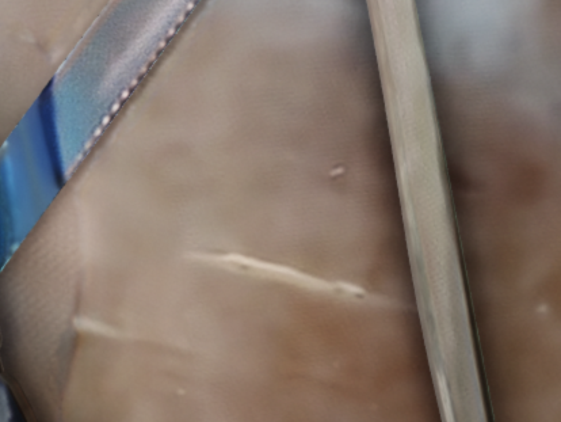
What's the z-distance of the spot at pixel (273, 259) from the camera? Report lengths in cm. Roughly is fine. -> 36 cm.
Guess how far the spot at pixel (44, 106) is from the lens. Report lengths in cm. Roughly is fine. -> 36 cm.
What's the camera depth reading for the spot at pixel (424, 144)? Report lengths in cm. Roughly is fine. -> 35 cm.
